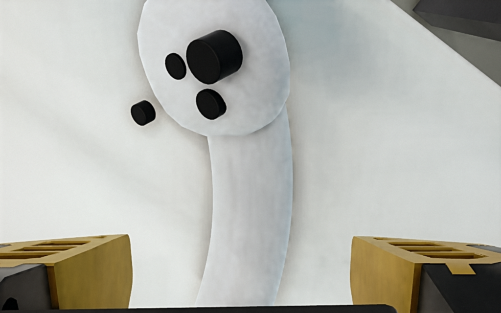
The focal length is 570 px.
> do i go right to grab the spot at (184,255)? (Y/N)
N
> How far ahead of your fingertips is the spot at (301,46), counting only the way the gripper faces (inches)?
about 3 in
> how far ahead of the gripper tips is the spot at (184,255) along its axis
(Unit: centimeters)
about 7 cm
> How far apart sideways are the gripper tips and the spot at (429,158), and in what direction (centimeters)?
right 7 cm
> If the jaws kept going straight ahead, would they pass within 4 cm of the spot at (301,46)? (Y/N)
N
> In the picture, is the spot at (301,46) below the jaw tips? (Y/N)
N
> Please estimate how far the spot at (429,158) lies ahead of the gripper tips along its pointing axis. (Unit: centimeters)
about 7 cm
